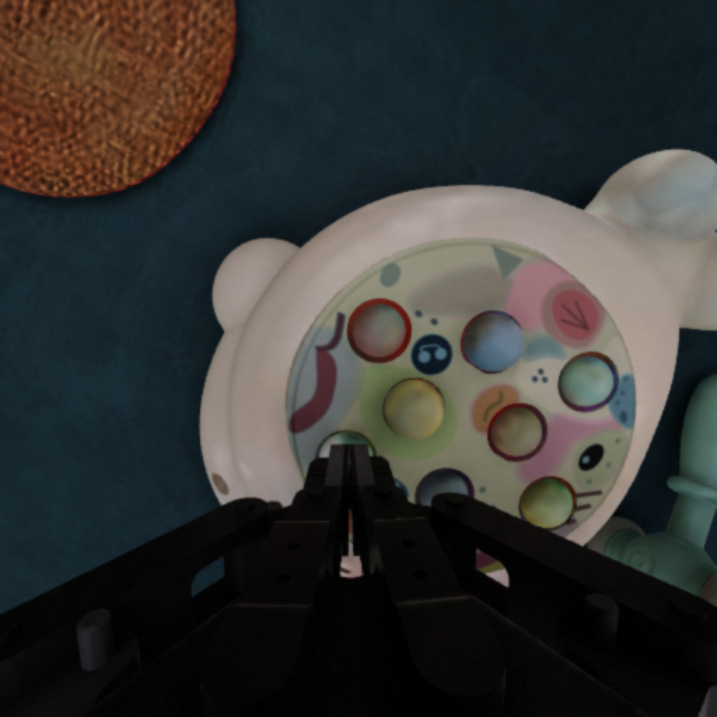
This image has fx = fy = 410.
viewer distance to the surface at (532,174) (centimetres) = 20.2
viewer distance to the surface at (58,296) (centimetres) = 20.1
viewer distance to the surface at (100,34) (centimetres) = 18.0
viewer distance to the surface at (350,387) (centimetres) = 16.4
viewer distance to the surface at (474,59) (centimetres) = 19.3
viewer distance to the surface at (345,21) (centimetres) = 18.8
